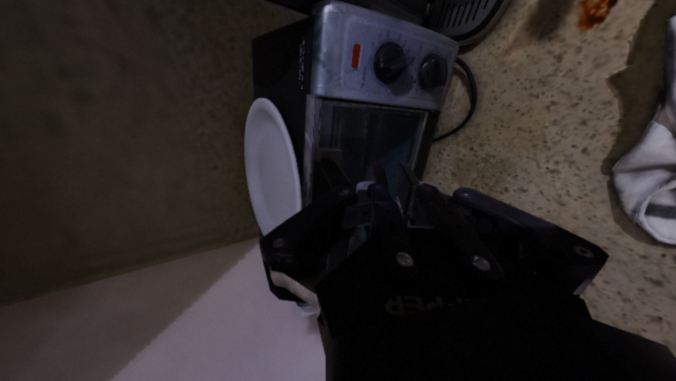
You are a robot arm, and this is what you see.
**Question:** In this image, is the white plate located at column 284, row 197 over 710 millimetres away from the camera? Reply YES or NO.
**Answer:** NO.

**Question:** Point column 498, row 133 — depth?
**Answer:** Roughly 27.5 centimetres.

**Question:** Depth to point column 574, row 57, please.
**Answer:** Roughly 21.4 centimetres.

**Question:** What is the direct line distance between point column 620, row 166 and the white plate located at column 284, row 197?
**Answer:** Roughly 34.8 centimetres.

